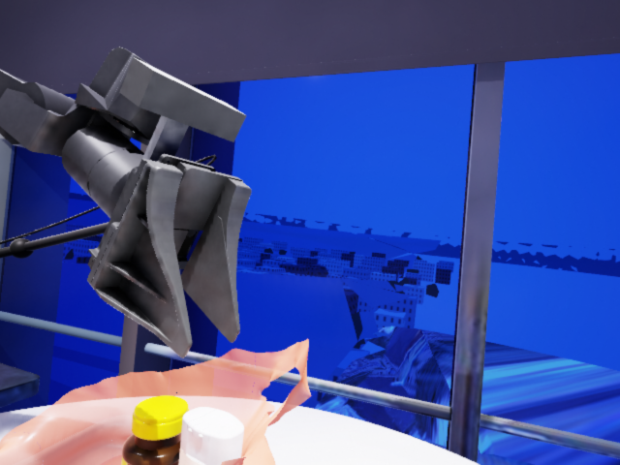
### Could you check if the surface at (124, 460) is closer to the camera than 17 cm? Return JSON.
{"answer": false}

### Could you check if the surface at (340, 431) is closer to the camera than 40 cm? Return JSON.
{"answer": false}

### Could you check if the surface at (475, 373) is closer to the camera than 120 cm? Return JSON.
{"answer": true}

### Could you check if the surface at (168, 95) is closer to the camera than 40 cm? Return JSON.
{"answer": true}

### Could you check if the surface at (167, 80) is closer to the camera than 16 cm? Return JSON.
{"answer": false}

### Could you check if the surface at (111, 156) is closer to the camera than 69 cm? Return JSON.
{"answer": true}

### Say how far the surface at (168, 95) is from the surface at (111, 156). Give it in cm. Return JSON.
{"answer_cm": 8.1}

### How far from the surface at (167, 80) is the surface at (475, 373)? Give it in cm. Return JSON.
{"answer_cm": 90.8}

